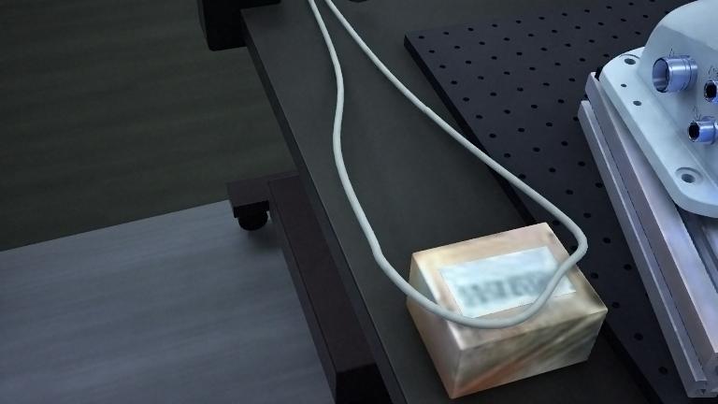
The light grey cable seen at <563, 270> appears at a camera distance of 0.4 m.
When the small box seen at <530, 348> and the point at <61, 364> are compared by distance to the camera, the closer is the small box seen at <530, 348>.
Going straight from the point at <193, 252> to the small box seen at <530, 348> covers 1.1 m.
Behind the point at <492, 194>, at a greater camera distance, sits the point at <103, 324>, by 0.8 m.
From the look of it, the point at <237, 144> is 1.7 m from the camera.
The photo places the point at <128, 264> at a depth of 1.4 m.
